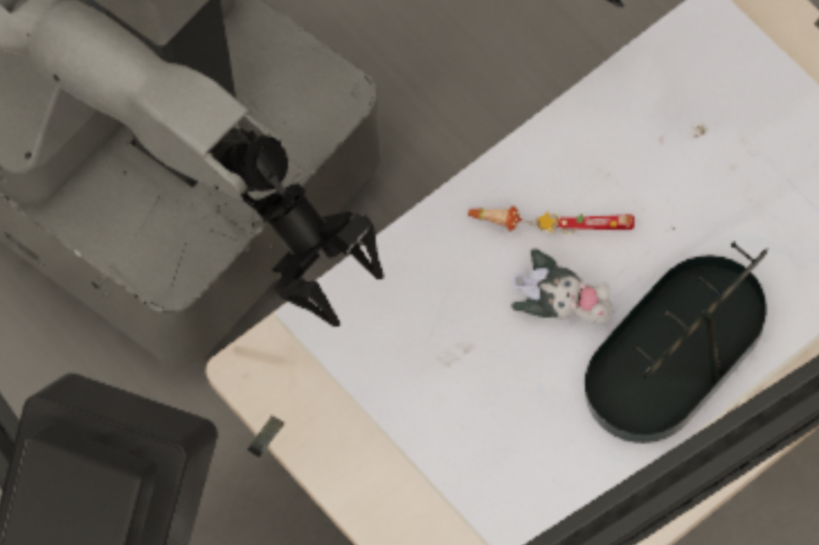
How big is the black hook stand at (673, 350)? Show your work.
Actual size ≈ 32.4 cm
Edges: (603, 430), (765, 247)
Size in pixels = √((765 − 603)² + (430 − 247)²) = 244 px
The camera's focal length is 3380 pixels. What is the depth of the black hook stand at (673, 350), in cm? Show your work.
Depth = focal length × actual size ÷ size in pixels = 3380 × 32.4 ÷ 244 = 448.8 cm
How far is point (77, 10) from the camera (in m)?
4.159
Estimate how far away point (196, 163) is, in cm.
411.2
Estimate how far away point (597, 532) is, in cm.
267.7
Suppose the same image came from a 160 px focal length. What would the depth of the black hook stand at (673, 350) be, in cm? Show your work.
Depth = focal length × actual size ÷ size in pixels = 160 × 32.4 ÷ 244 = 21.2 cm
